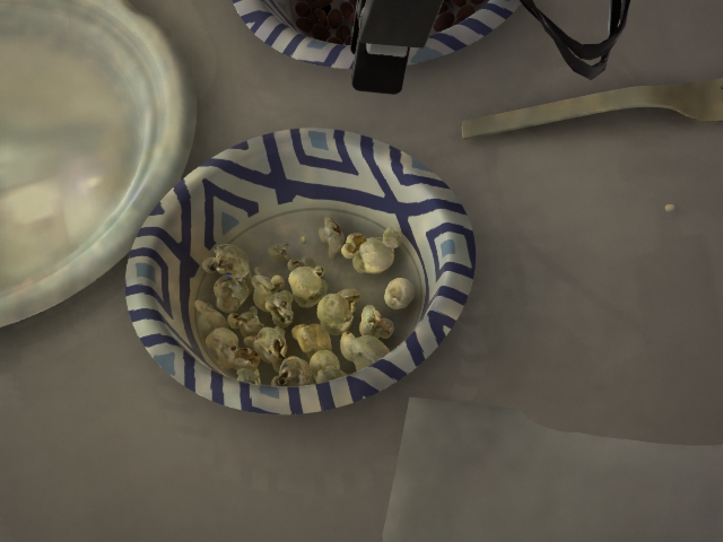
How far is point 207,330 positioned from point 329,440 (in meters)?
0.07

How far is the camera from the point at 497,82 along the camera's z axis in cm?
125.0

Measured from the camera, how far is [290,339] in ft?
3.87

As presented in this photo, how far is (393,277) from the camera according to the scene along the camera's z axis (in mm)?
1192

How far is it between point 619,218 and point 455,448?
0.447ft

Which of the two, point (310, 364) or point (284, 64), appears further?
point (284, 64)

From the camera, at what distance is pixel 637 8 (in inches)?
49.80

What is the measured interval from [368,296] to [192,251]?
0.08m

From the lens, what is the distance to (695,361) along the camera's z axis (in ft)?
3.75

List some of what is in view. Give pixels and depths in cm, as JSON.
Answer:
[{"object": "popcorn", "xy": [381, 251], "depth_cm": 118.6}, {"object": "cream fork", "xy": [705, 93], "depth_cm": 122.7}]

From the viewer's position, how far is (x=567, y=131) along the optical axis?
4.027 feet

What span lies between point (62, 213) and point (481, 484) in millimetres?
247

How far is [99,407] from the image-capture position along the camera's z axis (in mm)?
1174

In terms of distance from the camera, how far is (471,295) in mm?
1181

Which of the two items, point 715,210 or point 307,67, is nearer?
point 715,210

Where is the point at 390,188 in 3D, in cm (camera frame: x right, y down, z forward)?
(1.3, -3.6, 119.0)

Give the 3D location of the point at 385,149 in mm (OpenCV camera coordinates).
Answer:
(11, -53, 1192)
